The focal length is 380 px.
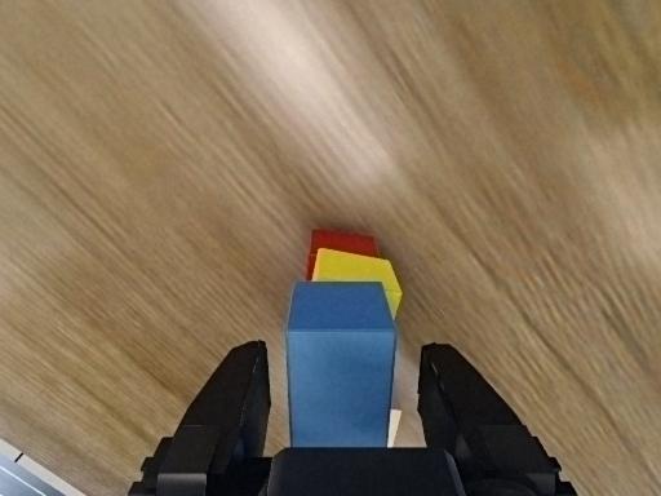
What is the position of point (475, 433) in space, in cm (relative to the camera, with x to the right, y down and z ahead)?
(3.4, 4.3, 9.0)

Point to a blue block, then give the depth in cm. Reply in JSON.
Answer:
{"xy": [320, 403], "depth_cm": 11.1}

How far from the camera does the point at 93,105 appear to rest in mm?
165

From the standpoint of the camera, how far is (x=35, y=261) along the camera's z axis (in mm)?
192

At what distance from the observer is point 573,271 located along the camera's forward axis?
196 millimetres

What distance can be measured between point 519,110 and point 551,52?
24 millimetres

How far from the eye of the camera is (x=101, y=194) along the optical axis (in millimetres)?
179

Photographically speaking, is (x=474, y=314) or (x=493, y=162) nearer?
(x=493, y=162)

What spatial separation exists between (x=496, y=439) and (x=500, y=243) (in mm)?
121

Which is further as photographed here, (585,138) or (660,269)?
(660,269)

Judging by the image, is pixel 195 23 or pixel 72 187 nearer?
pixel 195 23

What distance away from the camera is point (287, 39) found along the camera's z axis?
0.156 meters

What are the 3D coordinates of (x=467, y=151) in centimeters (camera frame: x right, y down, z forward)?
(6.2, -4.3, 17.3)

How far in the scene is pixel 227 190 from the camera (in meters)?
0.179

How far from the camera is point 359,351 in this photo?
10.5cm

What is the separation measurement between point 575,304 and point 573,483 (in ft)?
0.459

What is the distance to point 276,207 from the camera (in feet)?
0.598

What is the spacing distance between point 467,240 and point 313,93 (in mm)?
101
